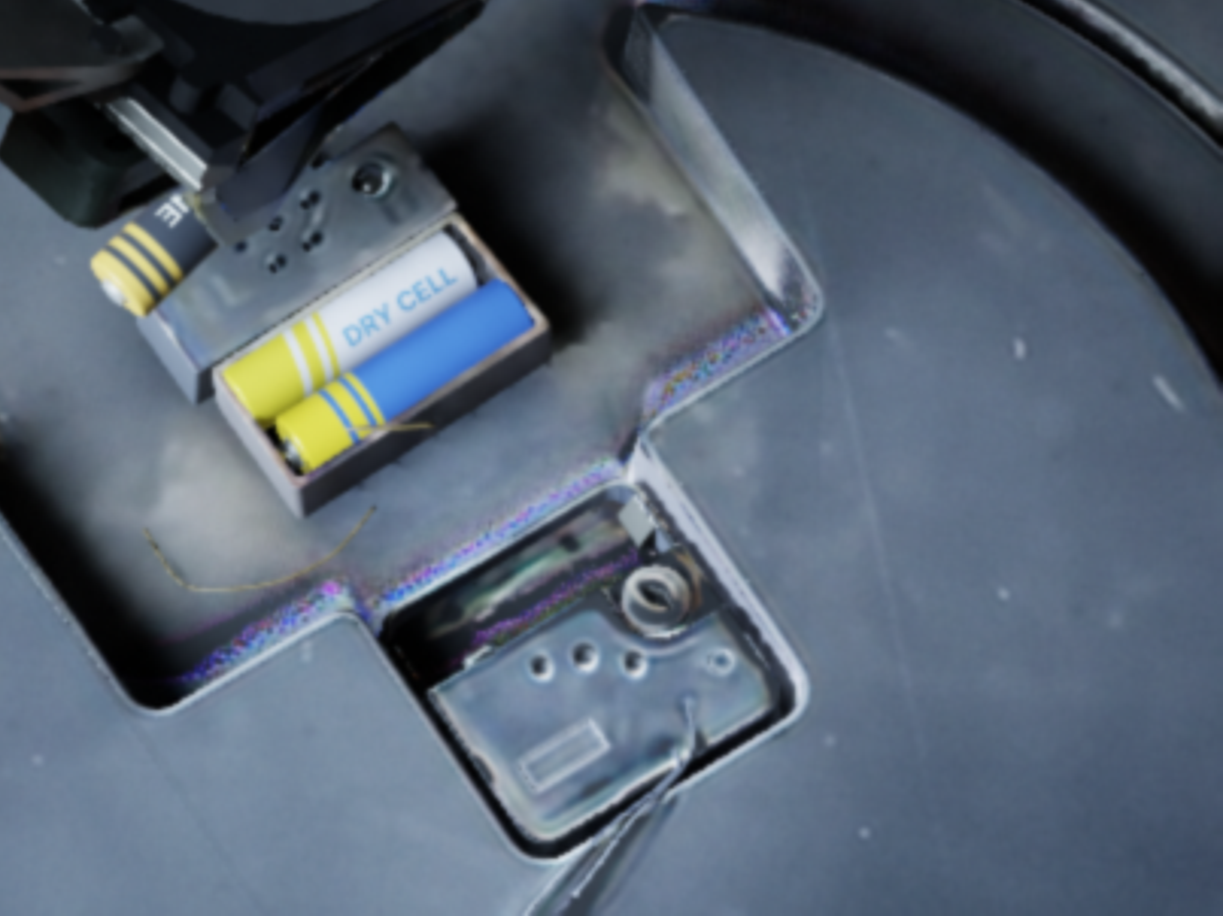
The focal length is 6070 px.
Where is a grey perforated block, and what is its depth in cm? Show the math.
Position in the image: (210, 326)
Opposite edges: (227, 419), (473, 231)
Span in the image = √((473 − 227)² + (419 − 231)²) = 310 px
Physical span ≈ 5.7 cm
Distance = focal length × physical span / span in the image = 6070 × 5.7 / 310 = 111.6 cm
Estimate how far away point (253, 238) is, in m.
1.106
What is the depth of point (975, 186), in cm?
109.9
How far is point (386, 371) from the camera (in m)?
1.095
